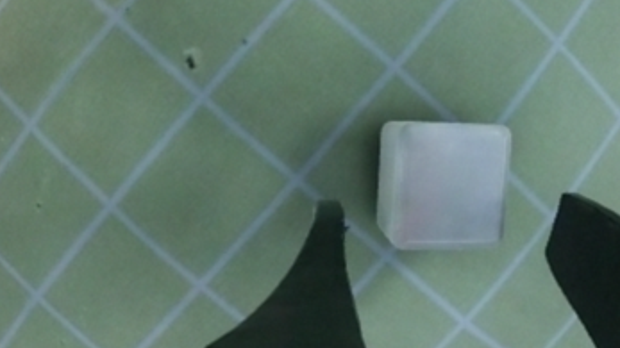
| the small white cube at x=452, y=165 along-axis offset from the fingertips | 0.8 cm |
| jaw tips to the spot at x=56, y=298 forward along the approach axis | 1.5 cm |
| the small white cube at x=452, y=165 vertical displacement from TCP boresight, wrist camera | Up: 1.4 cm |
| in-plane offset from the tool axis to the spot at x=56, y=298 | Left: 12.5 cm, down: 4.5 cm |
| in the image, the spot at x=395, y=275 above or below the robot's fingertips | Below |
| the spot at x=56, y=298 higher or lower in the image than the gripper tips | Lower |
